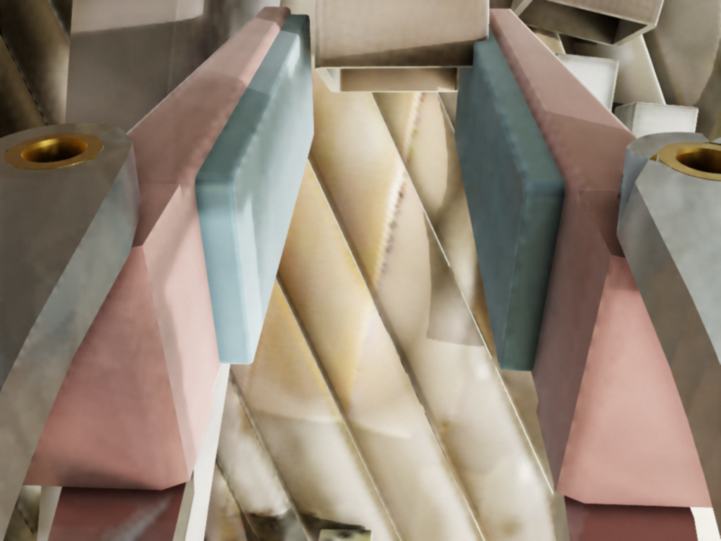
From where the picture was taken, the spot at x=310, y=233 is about 169 mm away.
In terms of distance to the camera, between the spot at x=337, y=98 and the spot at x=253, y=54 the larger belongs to the spot at x=337, y=98.
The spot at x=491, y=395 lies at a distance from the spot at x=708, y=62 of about 95 mm.
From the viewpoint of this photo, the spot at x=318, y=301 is 172 mm away.
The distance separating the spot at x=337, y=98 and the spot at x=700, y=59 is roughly 86 mm.
